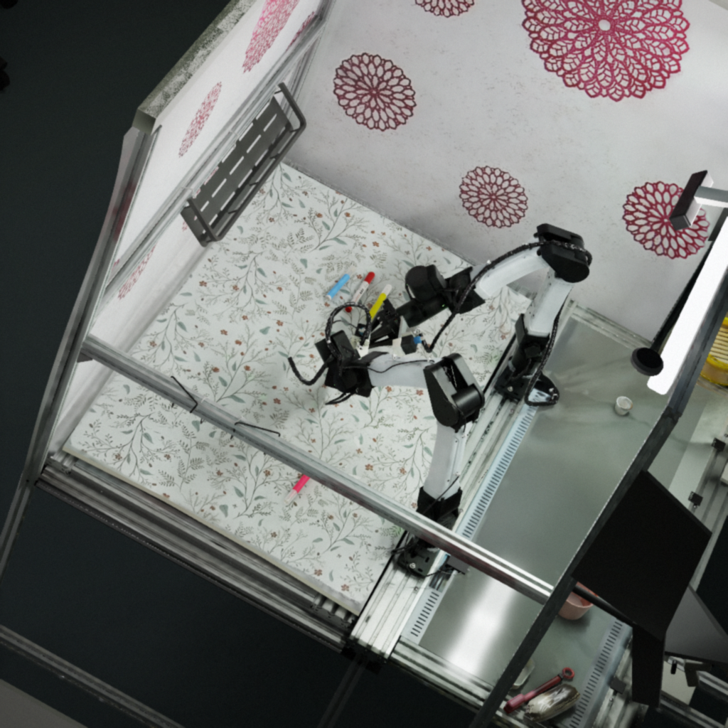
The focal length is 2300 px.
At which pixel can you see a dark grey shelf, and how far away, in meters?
[239, 170], 4.940 meters

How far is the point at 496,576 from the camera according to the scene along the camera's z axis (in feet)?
14.423

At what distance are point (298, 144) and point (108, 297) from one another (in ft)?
3.973

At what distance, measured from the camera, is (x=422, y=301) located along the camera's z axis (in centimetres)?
506.5

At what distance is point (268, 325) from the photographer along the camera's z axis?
516.5 cm

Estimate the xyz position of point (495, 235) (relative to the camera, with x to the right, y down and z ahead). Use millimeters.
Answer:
(316, -308, 5512)

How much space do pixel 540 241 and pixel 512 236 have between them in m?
0.503

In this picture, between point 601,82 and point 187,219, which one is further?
point 601,82

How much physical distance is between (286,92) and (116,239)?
0.942 metres

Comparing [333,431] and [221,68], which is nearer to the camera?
[221,68]

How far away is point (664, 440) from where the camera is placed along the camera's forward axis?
4.005 metres

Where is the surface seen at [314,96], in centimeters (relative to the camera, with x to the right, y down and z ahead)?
(-11.7, -63.6, 546.4)

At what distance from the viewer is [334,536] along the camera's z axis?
4814 mm

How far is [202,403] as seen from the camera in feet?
14.548

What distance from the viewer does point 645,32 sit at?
501.0 centimetres

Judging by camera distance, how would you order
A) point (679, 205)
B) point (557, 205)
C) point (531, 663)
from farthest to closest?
point (557, 205), point (531, 663), point (679, 205)

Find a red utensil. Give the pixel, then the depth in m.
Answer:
(513,702), 4.628 m

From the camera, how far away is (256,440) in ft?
14.518

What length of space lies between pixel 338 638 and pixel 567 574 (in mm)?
615
